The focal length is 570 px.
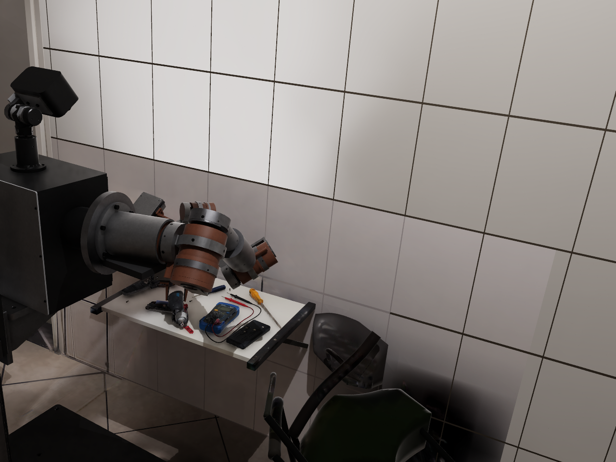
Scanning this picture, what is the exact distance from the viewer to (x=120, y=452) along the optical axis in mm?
1642

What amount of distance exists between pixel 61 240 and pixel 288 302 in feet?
3.08

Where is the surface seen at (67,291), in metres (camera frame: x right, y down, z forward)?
(-0.522, 0.132, 1.240)

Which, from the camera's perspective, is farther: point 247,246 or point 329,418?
point 329,418

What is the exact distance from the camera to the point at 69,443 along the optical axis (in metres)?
1.66

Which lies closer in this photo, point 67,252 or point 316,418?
point 67,252

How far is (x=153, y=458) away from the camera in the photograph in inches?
64.18

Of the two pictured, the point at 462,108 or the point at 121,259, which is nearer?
the point at 121,259

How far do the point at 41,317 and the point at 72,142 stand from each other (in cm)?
114.6

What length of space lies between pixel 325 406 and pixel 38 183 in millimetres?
996

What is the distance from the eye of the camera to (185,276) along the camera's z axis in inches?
42.96

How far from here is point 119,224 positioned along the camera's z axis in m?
1.15

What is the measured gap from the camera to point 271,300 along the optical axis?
1993mm

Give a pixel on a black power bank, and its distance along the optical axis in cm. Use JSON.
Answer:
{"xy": [260, 328], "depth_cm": 177.9}

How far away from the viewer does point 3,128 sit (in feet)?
10.19

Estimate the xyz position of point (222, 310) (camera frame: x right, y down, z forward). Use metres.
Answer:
(-0.276, 0.256, 1.835)

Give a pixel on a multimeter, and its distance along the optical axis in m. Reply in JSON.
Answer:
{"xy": [217, 314], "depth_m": 1.797}

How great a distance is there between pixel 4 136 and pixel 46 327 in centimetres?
108.4

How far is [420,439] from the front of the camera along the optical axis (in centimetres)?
176.3
